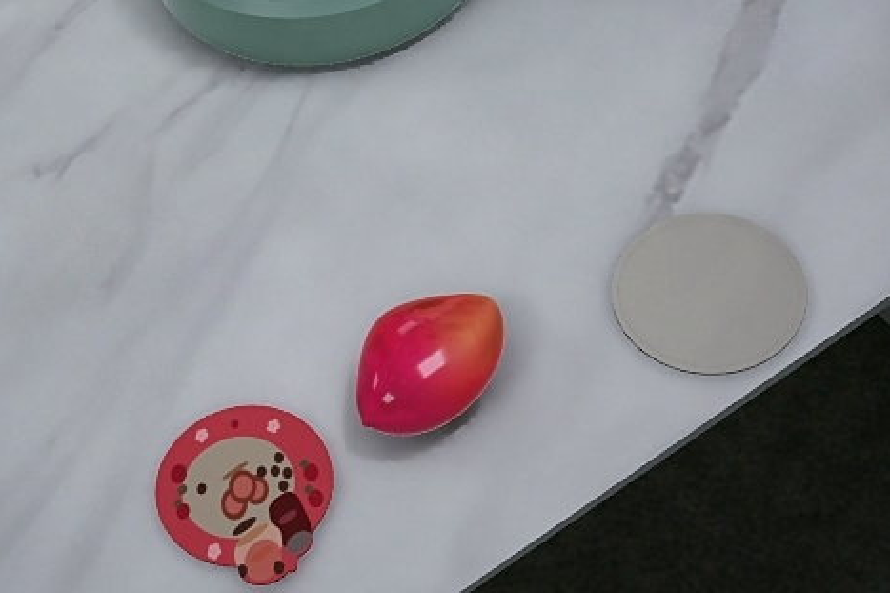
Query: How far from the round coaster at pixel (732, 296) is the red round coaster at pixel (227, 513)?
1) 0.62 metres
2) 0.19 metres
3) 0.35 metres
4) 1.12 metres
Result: 3) 0.35 metres
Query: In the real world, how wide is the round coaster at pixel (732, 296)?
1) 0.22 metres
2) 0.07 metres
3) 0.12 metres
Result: 3) 0.12 metres
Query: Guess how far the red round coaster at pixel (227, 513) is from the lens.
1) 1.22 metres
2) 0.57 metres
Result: 1) 1.22 metres
